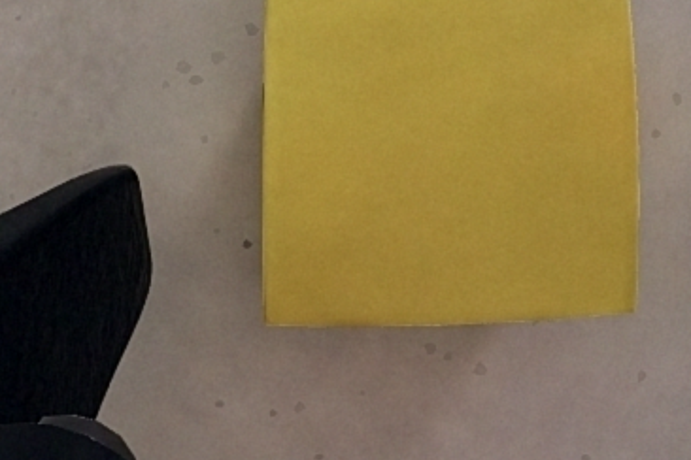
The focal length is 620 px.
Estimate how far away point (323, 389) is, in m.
0.15
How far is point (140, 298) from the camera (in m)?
0.09
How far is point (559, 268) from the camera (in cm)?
8.9
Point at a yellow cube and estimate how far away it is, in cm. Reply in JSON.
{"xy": [420, 119], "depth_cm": 9.1}
